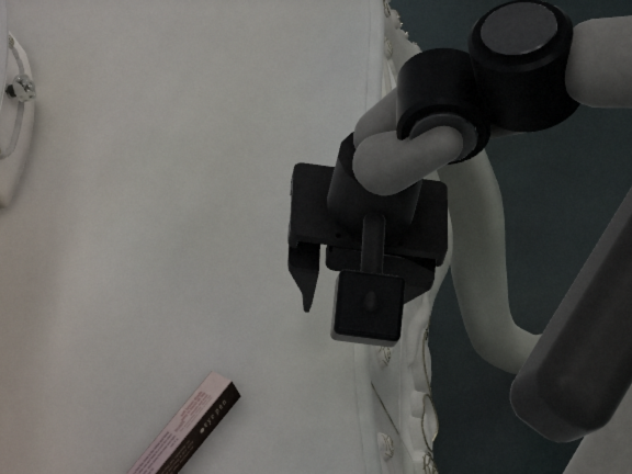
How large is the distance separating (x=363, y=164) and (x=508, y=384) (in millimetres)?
1181

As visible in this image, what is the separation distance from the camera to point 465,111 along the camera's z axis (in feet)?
4.866

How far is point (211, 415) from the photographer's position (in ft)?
5.808

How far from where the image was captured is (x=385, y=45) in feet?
6.850

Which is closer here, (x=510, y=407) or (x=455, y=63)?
(x=455, y=63)

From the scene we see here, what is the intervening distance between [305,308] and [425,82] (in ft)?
0.719

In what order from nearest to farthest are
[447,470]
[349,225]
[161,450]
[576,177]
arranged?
[349,225]
[161,450]
[447,470]
[576,177]

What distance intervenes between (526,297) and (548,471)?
0.772 ft

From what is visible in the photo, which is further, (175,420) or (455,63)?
(175,420)

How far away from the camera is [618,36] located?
4.756 ft

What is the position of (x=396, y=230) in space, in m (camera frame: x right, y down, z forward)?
(0.052, -0.004, 1.565)

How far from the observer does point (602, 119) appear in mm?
2863

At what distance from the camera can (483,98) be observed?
1.487 meters

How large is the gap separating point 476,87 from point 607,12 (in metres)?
1.503

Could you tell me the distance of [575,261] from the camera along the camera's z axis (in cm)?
274.6

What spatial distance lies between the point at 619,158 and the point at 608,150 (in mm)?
19

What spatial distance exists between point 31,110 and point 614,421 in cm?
106.7

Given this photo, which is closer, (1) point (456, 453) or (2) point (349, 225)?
(2) point (349, 225)

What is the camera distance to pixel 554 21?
1462 mm

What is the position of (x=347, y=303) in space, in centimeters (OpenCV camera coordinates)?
(1.9, 4.1, 151.0)

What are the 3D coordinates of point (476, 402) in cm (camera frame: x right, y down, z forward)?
(17.5, 18.0, 267.0)

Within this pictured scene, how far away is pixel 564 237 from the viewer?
2.772m

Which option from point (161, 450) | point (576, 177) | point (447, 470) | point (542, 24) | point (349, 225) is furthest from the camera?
point (576, 177)
